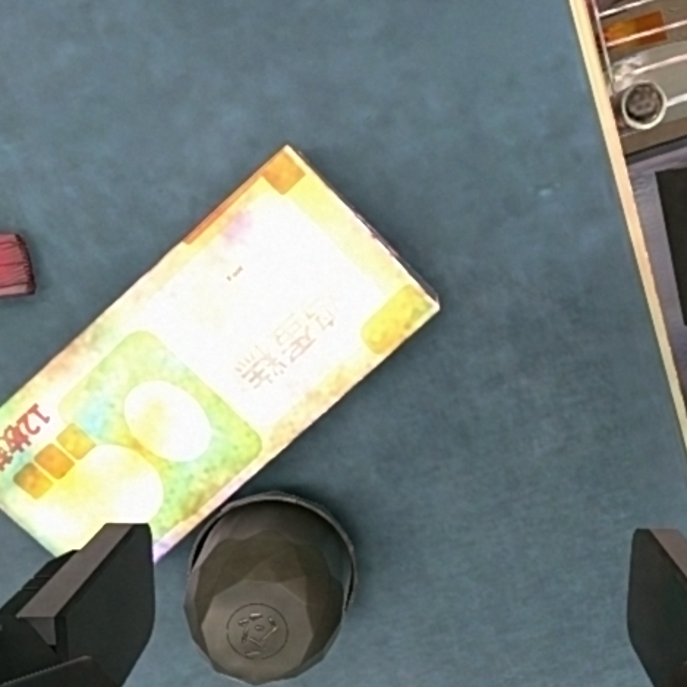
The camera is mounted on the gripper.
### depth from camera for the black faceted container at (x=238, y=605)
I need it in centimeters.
34.9 cm

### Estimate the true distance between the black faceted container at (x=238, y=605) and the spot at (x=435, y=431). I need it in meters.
0.127 m

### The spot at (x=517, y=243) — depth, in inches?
15.4 in

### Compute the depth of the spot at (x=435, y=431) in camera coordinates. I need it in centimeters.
40.7 cm

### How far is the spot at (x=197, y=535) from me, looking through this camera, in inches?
16.6 in

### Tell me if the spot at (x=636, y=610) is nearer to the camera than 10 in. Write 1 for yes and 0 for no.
1

